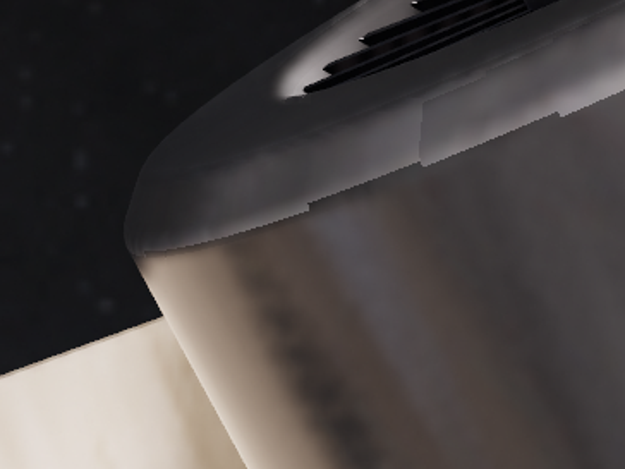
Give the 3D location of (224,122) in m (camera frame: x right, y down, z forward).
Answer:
(-0.007, -0.009, 0.469)

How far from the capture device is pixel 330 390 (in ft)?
1.44

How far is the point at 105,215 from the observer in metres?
1.42

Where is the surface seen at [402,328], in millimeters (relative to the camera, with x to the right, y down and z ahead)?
(7, 7, 428)

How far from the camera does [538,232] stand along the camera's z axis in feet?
1.36

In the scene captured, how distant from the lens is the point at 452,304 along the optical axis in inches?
16.66

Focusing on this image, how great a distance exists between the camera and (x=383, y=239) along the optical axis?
42.5cm

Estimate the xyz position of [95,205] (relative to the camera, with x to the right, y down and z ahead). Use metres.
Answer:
(-0.053, -0.007, 1.423)

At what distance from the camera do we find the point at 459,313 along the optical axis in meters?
0.42

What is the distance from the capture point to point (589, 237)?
41.4 cm

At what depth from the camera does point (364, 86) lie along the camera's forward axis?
439 mm

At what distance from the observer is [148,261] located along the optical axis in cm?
45.9
